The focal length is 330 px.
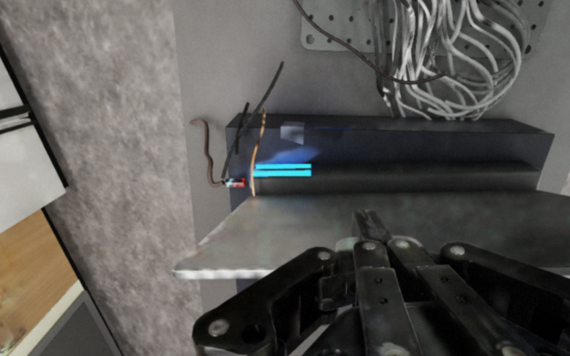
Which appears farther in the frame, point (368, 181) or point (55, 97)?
point (55, 97)

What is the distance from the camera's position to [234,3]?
443 millimetres

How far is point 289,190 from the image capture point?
0.387 m

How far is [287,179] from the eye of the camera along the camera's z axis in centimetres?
38.3

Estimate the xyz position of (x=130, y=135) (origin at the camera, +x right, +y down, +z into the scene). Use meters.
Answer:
(-0.655, -0.171, 1.419)

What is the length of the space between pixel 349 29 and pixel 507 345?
42.9 cm

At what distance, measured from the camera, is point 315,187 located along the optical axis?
15.13 inches

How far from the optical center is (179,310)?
1793mm

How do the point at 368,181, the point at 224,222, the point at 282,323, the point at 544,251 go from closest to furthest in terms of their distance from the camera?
the point at 282,323
the point at 544,251
the point at 224,222
the point at 368,181

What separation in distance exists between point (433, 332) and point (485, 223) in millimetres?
180

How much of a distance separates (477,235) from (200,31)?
0.418m

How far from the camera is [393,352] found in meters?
0.067

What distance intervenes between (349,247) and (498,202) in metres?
0.246

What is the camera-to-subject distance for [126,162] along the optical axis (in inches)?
57.75

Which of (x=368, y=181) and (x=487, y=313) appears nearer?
(x=487, y=313)

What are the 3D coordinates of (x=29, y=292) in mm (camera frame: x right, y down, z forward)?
(-1046, 478, 1323)

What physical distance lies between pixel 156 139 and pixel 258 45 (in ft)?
3.570

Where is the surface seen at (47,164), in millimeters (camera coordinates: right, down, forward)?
(-961, -46, 1351)

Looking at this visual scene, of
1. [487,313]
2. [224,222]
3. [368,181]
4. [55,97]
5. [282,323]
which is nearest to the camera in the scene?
[487,313]

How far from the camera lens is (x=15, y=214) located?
1.173 meters

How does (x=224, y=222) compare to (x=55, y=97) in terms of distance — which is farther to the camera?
(x=55, y=97)

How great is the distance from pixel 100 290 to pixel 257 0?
184.8 cm

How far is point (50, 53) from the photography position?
4.296 feet
